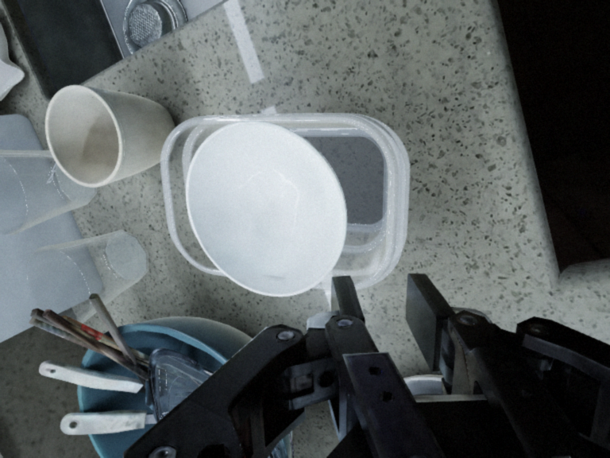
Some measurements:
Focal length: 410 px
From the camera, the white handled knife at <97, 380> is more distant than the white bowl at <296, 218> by 100 millimetres.
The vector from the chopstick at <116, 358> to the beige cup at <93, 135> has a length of 230 millimetres.
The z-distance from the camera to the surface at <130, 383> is 469 millimetres.
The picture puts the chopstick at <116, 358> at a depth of 411 millimetres.
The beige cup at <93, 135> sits 429 millimetres from the camera.
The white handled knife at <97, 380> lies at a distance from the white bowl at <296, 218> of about 297 millimetres.
